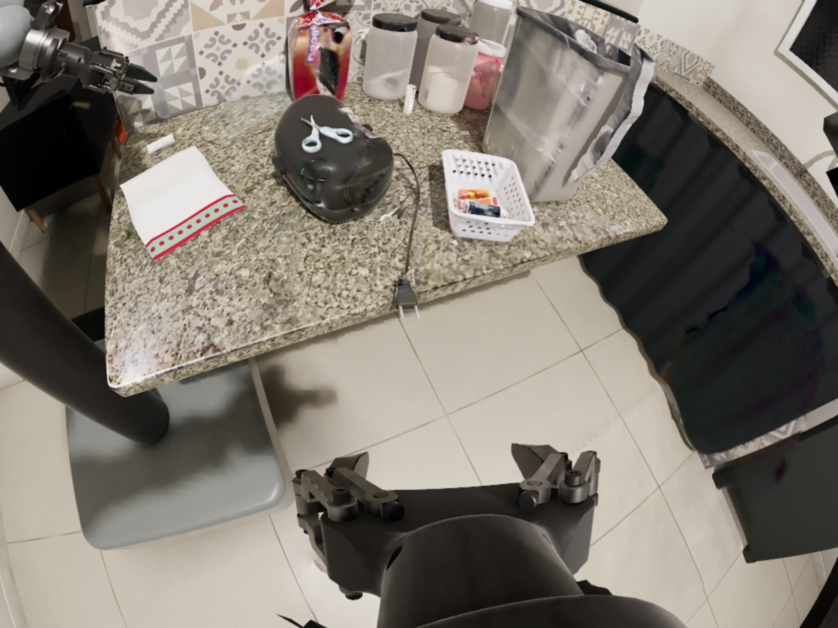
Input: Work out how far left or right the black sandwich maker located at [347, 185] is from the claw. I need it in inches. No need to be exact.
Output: Left: 4 in
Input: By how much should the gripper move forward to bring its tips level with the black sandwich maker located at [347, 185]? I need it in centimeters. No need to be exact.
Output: 18 cm
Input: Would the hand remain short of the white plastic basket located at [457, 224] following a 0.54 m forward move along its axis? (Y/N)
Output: N
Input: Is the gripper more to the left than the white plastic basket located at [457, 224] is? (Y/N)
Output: Y
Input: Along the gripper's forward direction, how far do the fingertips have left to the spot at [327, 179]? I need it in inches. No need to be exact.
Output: 7 in
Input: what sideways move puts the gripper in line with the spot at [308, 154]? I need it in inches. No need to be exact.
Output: Left: 6 in
